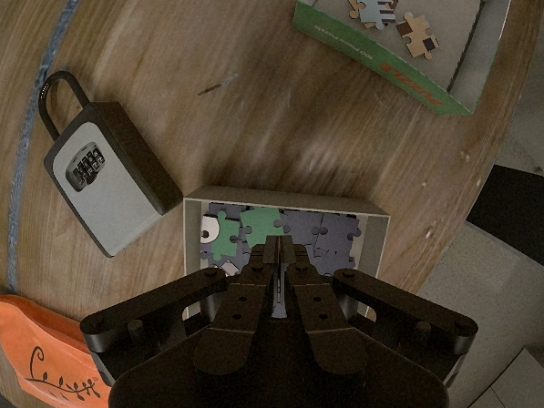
The spot at pixel 124,6 sits 20.5 centimetres from the camera.
Seen from the camera, the spot at pixel 179,221 lies further off than the spot at pixel 456,341 by about 19.2 centimetres.
The camera is separated from the spot at pixel 104,274 by 27.5 centimetres.
The distance from the camera to the spot at pixel 333,135 is 23.5 centimetres.
